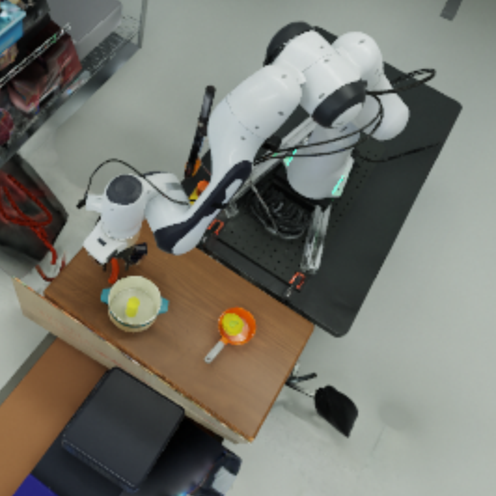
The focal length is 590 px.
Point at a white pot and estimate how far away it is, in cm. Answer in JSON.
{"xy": [148, 317], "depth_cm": 138.6}
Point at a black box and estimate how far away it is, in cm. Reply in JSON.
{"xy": [131, 437], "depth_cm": 125.9}
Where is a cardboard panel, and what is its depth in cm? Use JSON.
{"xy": [43, 312], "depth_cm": 132.0}
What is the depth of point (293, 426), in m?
1.907
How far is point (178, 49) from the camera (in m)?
2.774
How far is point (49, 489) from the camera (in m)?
1.228
